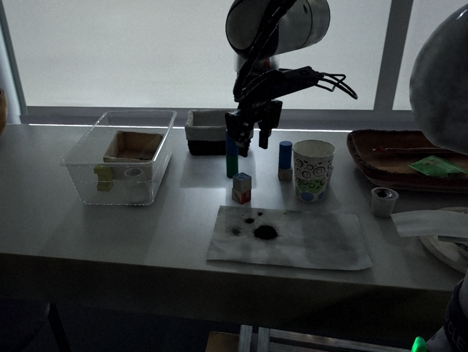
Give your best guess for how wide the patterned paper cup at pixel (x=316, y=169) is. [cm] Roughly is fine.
7cm
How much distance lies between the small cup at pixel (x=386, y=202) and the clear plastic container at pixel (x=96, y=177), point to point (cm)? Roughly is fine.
58cm
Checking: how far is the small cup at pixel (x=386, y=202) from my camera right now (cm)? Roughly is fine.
76cm
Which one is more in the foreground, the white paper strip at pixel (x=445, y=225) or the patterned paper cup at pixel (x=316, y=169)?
The white paper strip
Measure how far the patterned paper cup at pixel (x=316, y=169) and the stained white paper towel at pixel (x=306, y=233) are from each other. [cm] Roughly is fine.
13cm
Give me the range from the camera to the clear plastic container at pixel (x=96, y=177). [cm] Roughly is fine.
82cm
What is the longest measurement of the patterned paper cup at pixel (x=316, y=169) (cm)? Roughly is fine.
13cm
